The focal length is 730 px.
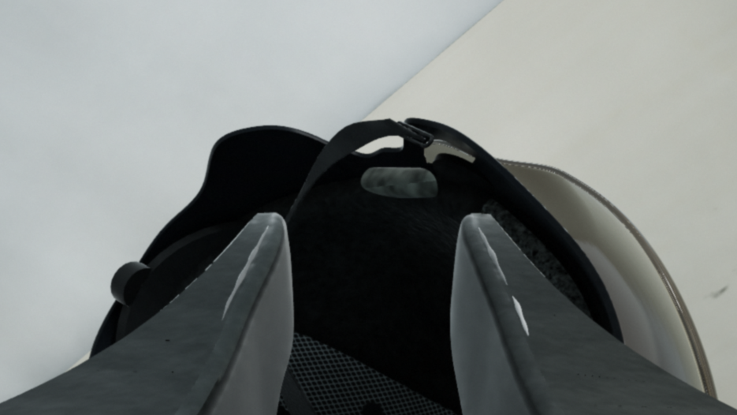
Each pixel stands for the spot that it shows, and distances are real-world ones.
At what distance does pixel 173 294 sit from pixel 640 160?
0.874 feet

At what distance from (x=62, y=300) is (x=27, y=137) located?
199 mm

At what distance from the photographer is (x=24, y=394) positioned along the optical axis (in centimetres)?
7.0

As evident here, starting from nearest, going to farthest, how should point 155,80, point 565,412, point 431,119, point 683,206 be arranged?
point 565,412
point 683,206
point 431,119
point 155,80

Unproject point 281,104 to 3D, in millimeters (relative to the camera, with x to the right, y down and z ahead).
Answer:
(-81, -96, 682)

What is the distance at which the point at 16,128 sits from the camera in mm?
668

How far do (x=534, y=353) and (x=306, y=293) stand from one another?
12.92 inches

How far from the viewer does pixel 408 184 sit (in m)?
0.275

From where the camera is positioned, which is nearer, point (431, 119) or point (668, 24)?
point (668, 24)

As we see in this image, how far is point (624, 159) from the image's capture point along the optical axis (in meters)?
0.421

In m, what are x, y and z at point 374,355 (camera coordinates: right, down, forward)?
(0.003, 0.082, 0.403)

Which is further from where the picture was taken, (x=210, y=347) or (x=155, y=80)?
(x=155, y=80)

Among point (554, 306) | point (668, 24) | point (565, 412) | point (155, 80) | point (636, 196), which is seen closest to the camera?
point (565, 412)

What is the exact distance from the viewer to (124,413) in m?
0.066

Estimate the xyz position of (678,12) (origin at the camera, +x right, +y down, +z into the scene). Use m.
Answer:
(0.200, -0.126, 0.468)

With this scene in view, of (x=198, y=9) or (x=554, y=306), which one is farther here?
(x=198, y=9)

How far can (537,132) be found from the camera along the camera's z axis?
1.626ft

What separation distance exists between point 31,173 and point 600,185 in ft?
1.738

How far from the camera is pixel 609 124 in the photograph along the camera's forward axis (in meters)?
0.449

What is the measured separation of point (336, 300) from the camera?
40.4cm

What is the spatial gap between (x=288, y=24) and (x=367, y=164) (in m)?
0.331

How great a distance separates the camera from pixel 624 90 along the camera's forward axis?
1.504 feet

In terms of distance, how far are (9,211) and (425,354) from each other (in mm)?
508
